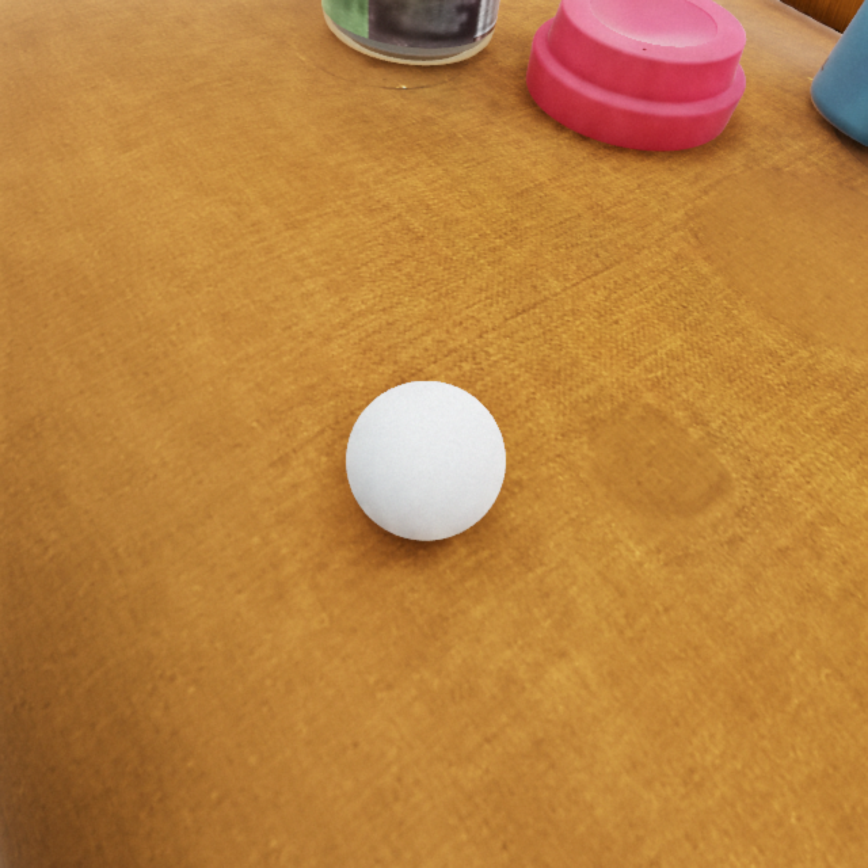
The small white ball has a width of 1.4 inches.
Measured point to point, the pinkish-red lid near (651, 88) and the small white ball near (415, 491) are 8.0 inches apart.
